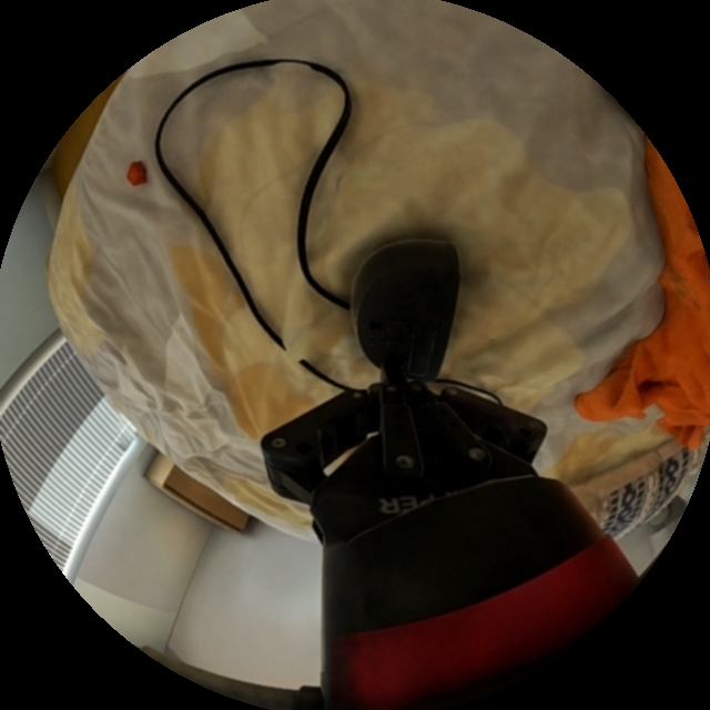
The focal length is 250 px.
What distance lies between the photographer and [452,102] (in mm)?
75

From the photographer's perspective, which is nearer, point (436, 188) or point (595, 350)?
point (436, 188)

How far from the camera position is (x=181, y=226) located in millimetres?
146

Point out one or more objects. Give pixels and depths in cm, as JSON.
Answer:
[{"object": "black power cord", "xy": [337, 130], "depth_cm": 8.8}]

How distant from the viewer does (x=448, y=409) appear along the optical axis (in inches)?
3.90

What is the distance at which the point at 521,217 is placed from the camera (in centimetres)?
11.2

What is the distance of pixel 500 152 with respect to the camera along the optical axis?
0.279ft

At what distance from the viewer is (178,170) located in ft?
0.390

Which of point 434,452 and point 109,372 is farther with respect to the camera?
point 109,372

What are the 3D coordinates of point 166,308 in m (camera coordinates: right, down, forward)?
(-0.202, -0.050, 0.215)

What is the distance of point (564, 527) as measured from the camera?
2.5cm

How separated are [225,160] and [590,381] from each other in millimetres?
363

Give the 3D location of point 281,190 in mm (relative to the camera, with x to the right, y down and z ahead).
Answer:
(-47, -105, 132)

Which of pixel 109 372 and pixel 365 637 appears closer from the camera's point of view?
pixel 365 637

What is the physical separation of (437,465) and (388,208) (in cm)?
12.3

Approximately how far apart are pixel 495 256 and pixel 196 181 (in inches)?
8.67

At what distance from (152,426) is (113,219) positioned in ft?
1.633

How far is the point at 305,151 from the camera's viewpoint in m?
0.115
